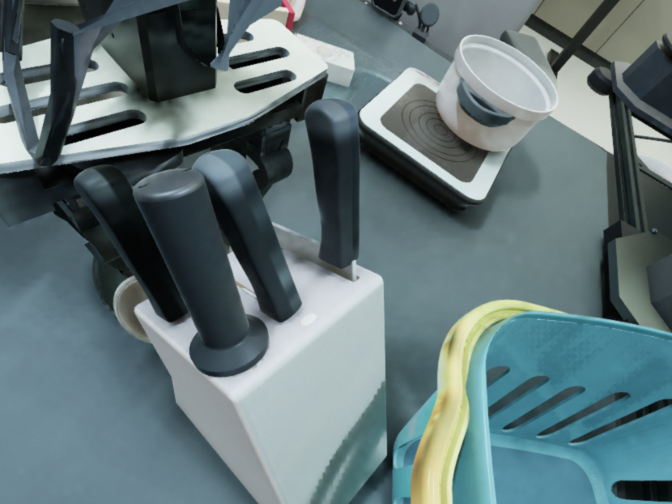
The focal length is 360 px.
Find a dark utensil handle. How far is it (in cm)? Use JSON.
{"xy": [331, 188], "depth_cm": 11.2}
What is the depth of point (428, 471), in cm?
12.1
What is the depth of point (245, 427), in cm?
11.1
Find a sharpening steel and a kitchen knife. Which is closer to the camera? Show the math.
Sharpening steel: pixel (203, 293), depth: about 9.1 cm
Kitchen knife: pixel (281, 305), depth: about 11.6 cm
Comparison: 9.1 < 11.6
Answer: sharpening steel
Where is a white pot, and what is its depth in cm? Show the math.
Location: (499, 113)
Edge pixels: (454, 57), (528, 132)
Span in the image = sqrt((528 - 454)^2 + (132 - 57)^2) = 105 px
Real span: about 10.6 cm
Depth = focal length * real span / span in the image = 360 * 10.6 / 105 = 36.3 cm
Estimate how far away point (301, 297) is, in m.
0.13
